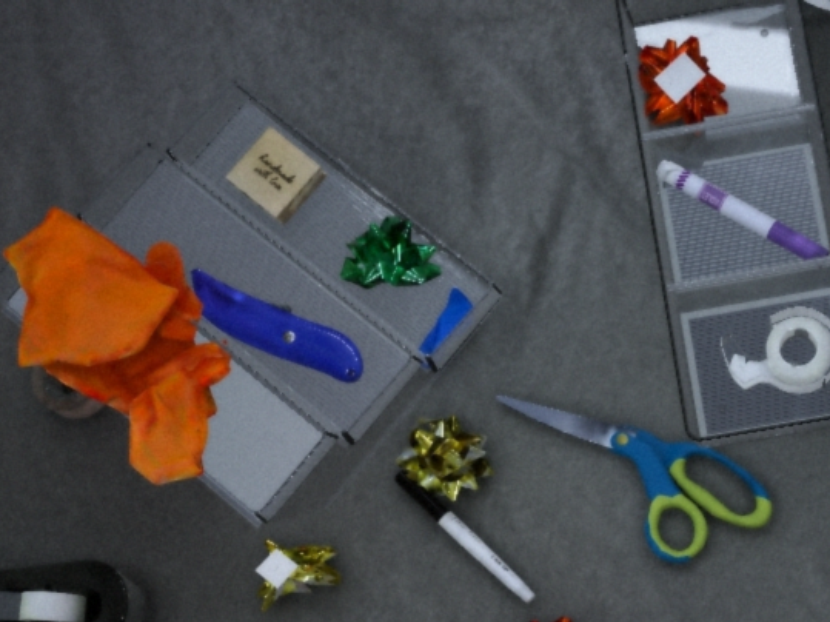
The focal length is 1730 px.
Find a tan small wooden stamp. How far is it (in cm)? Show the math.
Pixel: (277, 162)
Edges: (248, 150), (305, 200)
Size in pixels = sqrt((305 - 248)^2 + (200 - 150)^2) = 76 px
True size: about 5.4 cm
Depth = focal length * true size / size in pixels = 1730 * 5.4 / 76 = 122.9 cm
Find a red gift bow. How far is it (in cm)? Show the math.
Pixel: (669, 71)
Edges: (642, 87), (714, 75)
Size in pixels = sqrt((714 - 642)^2 + (87 - 75)^2) = 73 px
True size: about 5.3 cm
Depth = focal length * true size / size in pixels = 1730 * 5.3 / 73 = 125.6 cm
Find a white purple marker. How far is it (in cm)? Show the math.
Pixel: (690, 185)
Edges: (659, 166), (769, 228)
Size in pixels = sqrt((769 - 659)^2 + (228 - 166)^2) = 126 px
True size: about 9.2 cm
Depth = focal length * true size / size in pixels = 1730 * 9.2 / 126 = 126.3 cm
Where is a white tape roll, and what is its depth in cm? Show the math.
Pixel: (758, 371)
Edges: (773, 315), (795, 393)
Size in pixels = sqrt((795 - 773)^2 + (393 - 315)^2) = 81 px
True size: about 5.8 cm
Depth = focal length * true size / size in pixels = 1730 * 5.8 / 81 = 123.9 cm
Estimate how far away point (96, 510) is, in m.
1.242
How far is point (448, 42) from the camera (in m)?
1.290
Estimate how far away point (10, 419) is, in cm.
126.0
